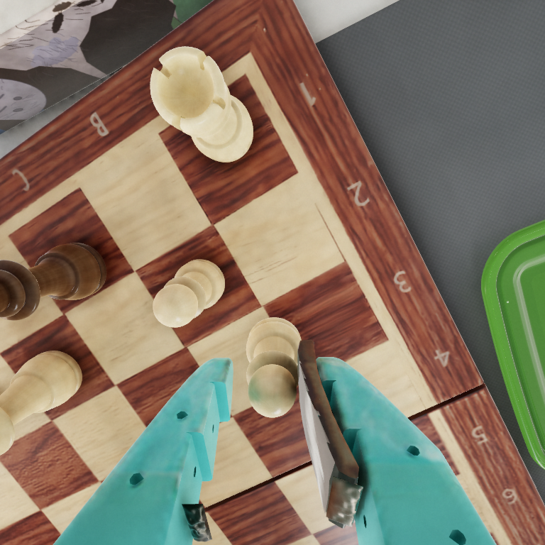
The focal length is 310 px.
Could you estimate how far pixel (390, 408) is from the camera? 2.0 inches
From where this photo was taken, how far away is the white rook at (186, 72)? 2.3 inches
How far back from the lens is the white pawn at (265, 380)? 2.4 inches
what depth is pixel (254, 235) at 3.8 inches
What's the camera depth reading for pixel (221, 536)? 4.9 inches
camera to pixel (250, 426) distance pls 4.4 inches
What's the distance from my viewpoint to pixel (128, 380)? 4.4 inches
